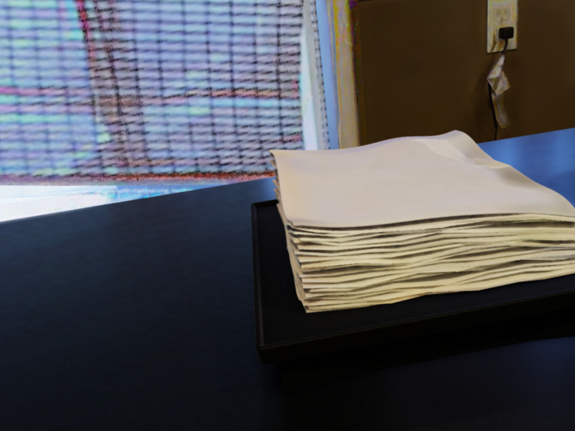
I'd like to know the distance between the spot at pixel (83, 263) and the spot at pixel (196, 377). Give it in centimetres. -> The distance is about 22.2 centimetres.
Please give distance of the spot at pixel (373, 143) from the spot at pixel (541, 294). Give it in centimetres. -> roughly 20.4 centimetres
Estimate how far from the lens the spot at pixel (373, 143) is. Give it in centimetres. -> That's 46.4 centimetres.
What depth would a depth sensor at the camera report for the spot at pixel (83, 263)? Give it in centimetres. -> 50.7 centimetres.
